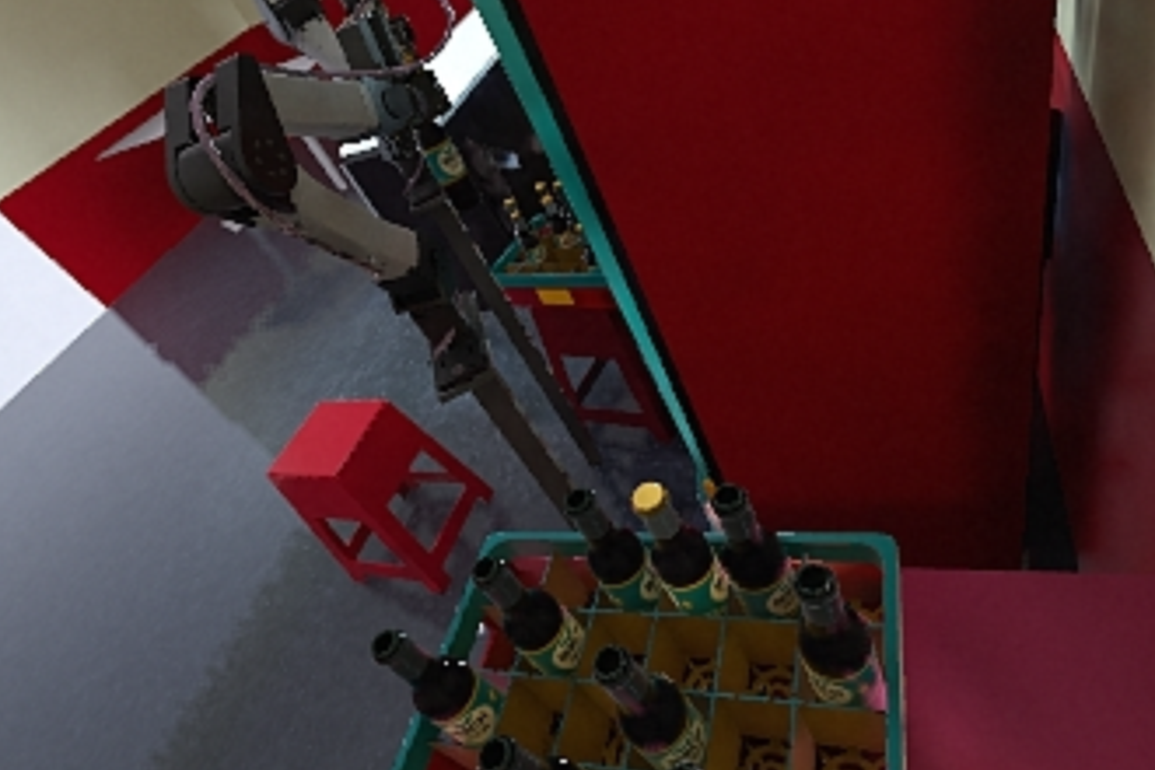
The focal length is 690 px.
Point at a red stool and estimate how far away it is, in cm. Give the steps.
Pixel: (369, 453)
Edge pixels: (300, 430), (447, 553)
Span in the image = sqrt((447 - 300)^2 + (553 - 430)^2) = 192 px
Physical span: about 50.4 cm
Distance from the camera = focal length * physical span / span in the image = 690 * 50.4 / 192 = 181.1 cm
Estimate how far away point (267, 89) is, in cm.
63.5
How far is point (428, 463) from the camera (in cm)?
229.5
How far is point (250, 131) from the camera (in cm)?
60.8
